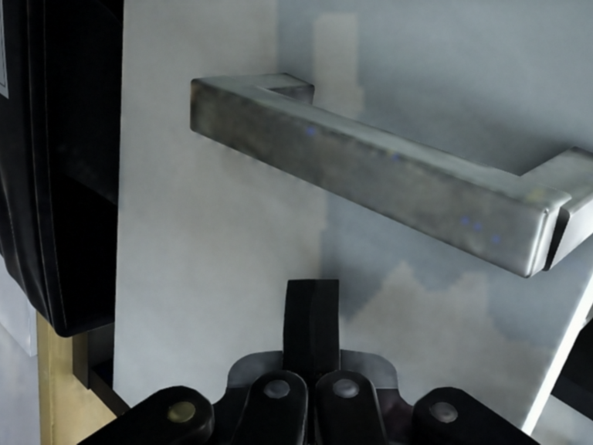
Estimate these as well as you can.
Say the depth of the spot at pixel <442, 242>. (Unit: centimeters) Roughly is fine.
15cm

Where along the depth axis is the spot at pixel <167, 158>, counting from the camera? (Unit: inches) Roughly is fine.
8in

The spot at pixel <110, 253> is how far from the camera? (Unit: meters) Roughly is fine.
0.38m

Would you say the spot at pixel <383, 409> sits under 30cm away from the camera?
Yes

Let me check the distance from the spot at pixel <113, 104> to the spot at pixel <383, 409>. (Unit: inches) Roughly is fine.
14in

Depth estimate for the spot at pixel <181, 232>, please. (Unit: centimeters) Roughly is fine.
22cm

